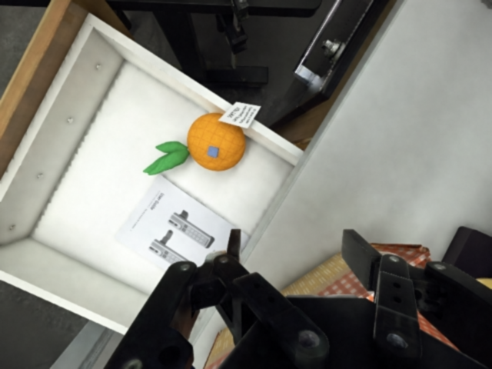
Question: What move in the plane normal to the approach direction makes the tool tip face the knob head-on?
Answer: Right 5.2 inches / up 9.3 inches

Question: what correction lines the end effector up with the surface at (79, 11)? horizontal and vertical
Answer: Left 9.6 inches / up 8.9 inches

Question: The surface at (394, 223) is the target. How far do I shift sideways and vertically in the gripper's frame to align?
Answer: Right 6.5 inches / down 1.7 inches

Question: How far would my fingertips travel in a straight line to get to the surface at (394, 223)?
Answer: Roughly 8.4 inches

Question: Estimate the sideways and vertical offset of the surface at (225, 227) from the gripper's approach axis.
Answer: Left 2.8 inches / down 4.2 inches

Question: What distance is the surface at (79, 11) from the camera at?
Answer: Roughly 11.4 inches

